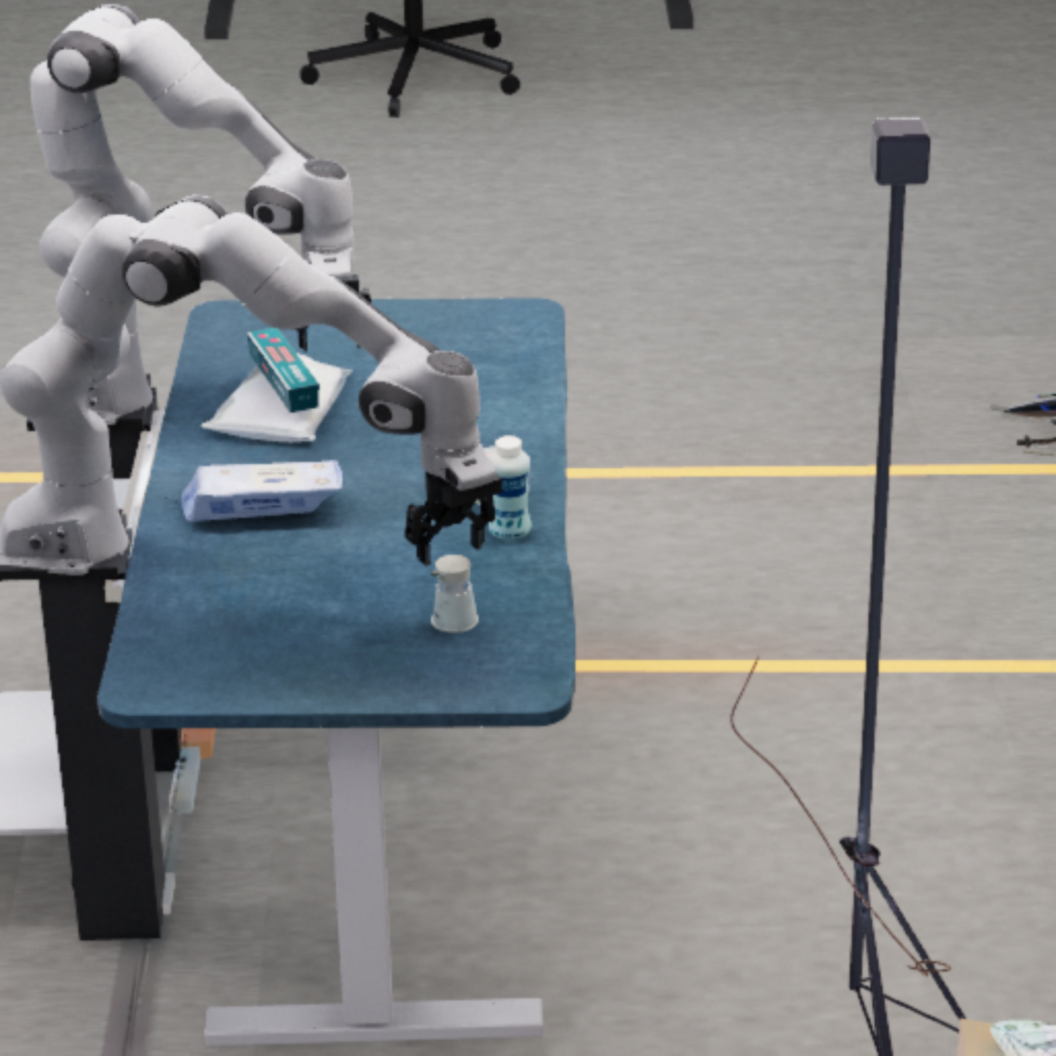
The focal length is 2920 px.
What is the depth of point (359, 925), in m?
4.730
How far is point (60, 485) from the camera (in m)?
4.641
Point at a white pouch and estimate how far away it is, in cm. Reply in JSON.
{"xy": [254, 403], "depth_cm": 510.8}
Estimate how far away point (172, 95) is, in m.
4.797
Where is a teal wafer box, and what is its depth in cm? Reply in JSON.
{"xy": [267, 345], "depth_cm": 516.4}
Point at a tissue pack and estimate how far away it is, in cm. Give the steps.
Location: (219, 491)
Endpoints: (259, 464), (262, 515)
Size in the image = √((262 − 259)² + (515 − 464)²) = 51 px
True size ≈ 8.7 cm
Depth = focal length × true size / size in the image = 2920 × 8.7 / 51 = 498.1 cm
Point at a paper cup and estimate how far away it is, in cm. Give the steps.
Location: (448, 619)
Endpoints: (433, 613), (476, 608)
Size in the image = √((476 − 433)² + (613 − 608)²) = 43 px
True size ≈ 6.7 cm
Depth = focal length × true size / size in the image = 2920 × 6.7 / 43 = 455.0 cm
